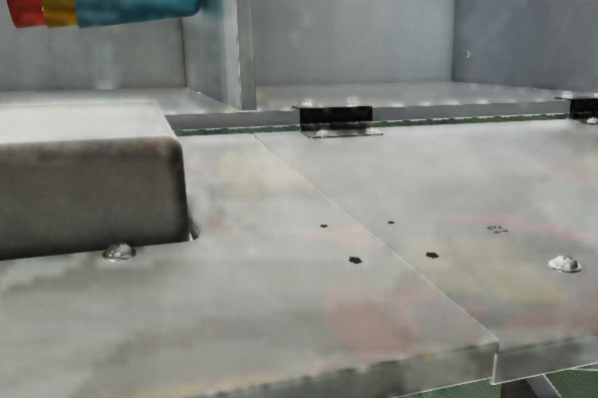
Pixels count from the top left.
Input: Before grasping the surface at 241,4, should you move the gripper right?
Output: No.
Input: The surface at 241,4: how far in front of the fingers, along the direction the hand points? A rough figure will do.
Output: Roughly 19 cm.
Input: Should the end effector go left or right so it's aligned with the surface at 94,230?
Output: Left.
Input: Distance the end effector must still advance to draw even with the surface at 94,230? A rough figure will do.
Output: Roughly 2 cm.
